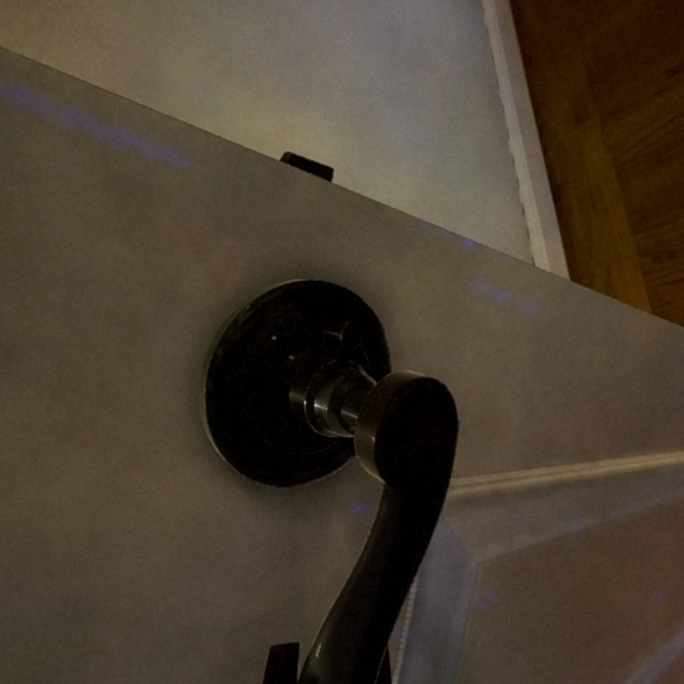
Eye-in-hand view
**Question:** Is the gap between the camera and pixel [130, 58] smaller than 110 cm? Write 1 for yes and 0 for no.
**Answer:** 1

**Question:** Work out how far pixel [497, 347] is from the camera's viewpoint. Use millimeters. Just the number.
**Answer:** 190

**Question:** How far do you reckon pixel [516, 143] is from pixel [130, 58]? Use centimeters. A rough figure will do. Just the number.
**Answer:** 86

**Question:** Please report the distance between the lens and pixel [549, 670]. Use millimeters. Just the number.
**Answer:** 277

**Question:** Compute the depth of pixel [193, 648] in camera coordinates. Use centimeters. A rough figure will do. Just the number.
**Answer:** 13

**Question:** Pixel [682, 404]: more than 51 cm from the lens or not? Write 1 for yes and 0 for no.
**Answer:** 0

